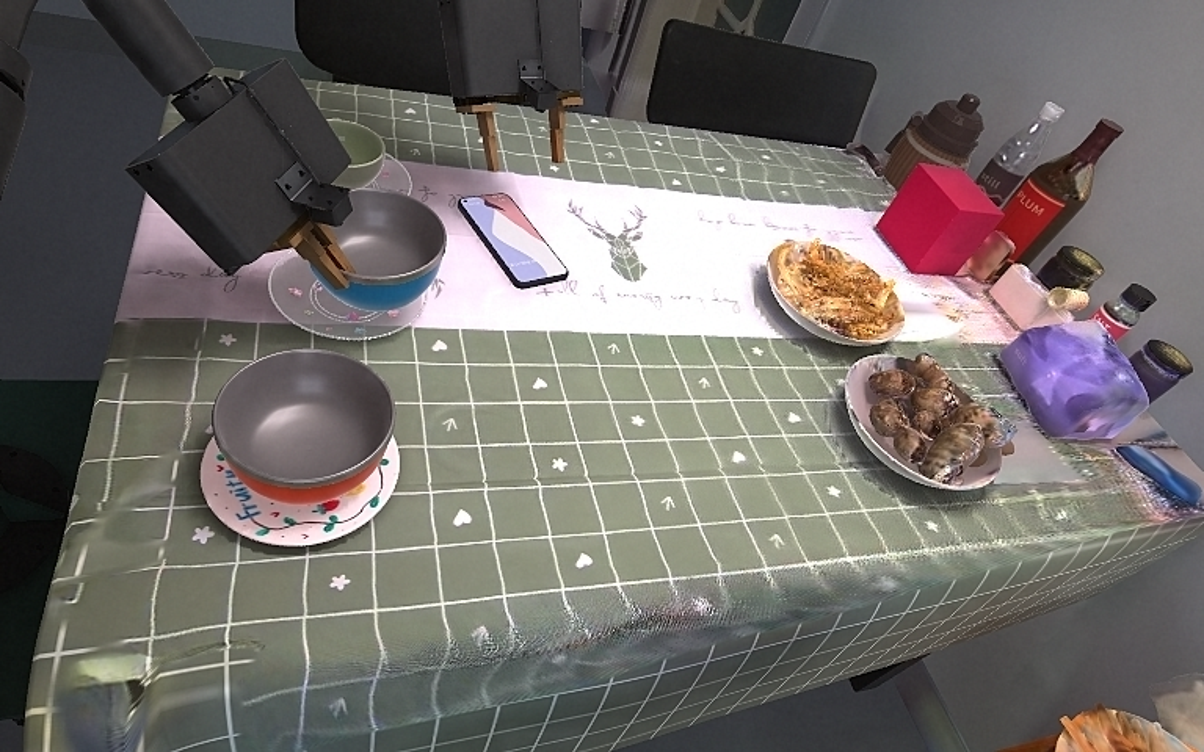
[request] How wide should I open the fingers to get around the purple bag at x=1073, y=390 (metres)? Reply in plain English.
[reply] Around 0.128 meters across.
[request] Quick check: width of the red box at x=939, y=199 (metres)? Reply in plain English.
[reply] It's about 0.137 meters across.
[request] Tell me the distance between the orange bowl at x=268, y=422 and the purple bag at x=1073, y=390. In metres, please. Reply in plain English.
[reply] approx 0.867 meters
